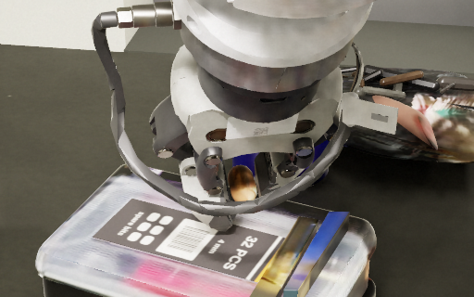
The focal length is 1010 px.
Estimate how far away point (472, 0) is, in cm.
232.0
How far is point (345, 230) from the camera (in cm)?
54.8
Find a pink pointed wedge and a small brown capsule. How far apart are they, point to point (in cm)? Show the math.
Pink pointed wedge: at (412, 123), depth ≈ 72.2 cm
Small brown capsule: at (237, 182), depth ≈ 55.8 cm
Gap in the image plane ≈ 13.0 cm
Depth gap = 72.2 − 55.8 = 16.4 cm
Distance = √(gap in the image plane² + depth gap²) = √(13.0² + 16.4²) = 20.9 cm
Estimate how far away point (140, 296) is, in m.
0.51
